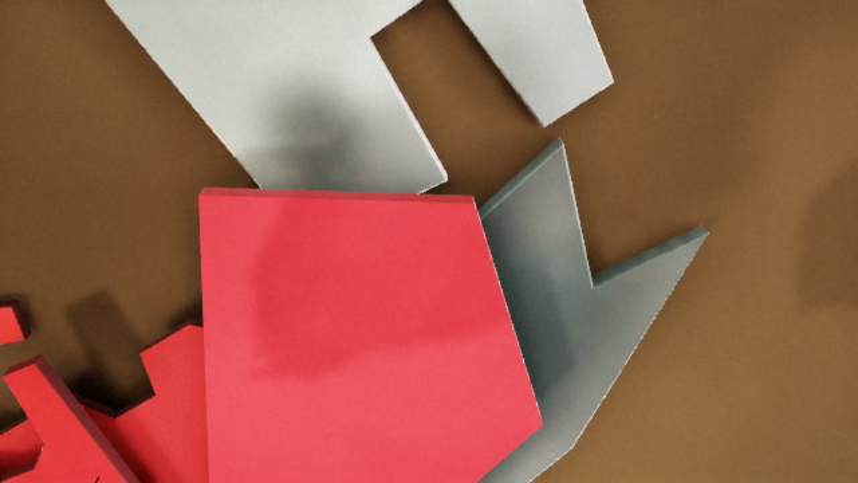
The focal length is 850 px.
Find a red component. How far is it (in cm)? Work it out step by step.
Location: (345, 383)
Edges: (203, 335), (516, 335)
Size in pixels = 516 - 203 = 313 px
Actual size: about 4.1 cm
Depth = focal length * actual size / size in pixels = 850 * 4.1 / 313 = 11.1 cm
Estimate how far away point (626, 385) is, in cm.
13.0
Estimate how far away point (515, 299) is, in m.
0.120
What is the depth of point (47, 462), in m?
0.118
